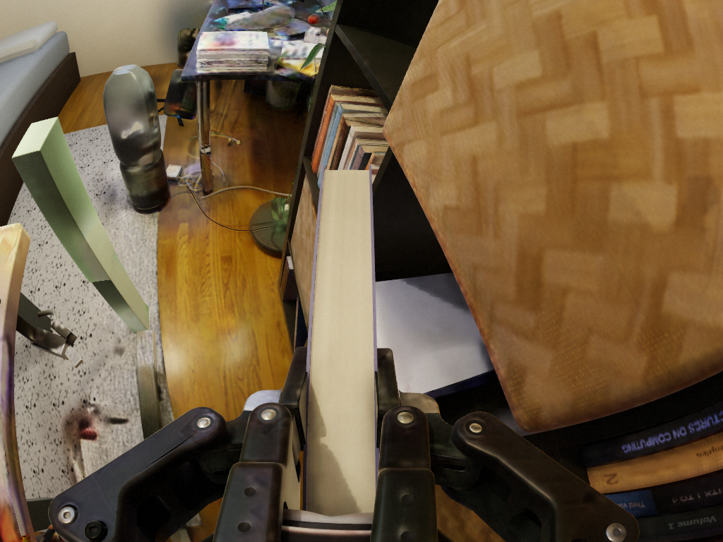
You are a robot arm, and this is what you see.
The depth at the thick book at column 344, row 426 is 3.9 inches.
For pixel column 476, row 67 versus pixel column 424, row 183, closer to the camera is pixel column 476, row 67.
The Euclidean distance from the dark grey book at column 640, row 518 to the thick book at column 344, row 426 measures 10.1 inches.
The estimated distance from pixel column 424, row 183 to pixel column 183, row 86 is 68.2 inches.
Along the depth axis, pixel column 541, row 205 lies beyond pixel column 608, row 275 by 1.3 inches.
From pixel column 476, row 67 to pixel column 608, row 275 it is 6.0 inches.
